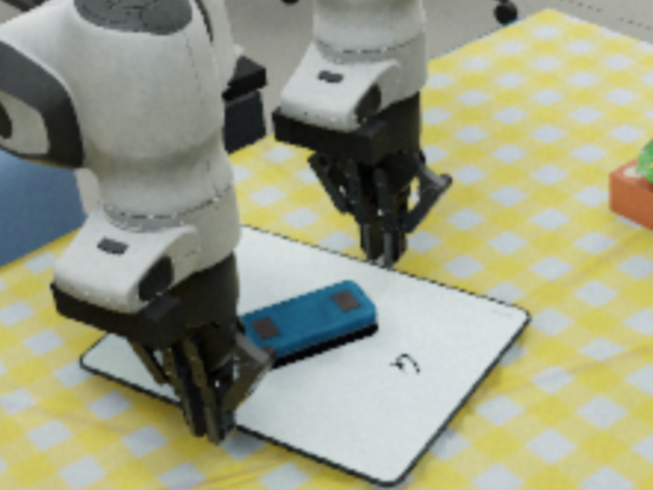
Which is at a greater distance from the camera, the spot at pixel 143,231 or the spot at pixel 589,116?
The more distant is the spot at pixel 589,116.

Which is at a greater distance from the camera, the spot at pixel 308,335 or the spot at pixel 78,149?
The more distant is the spot at pixel 308,335.

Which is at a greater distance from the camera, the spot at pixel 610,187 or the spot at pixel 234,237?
The more distant is the spot at pixel 610,187.

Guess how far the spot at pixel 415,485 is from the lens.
Depth: 92 cm.

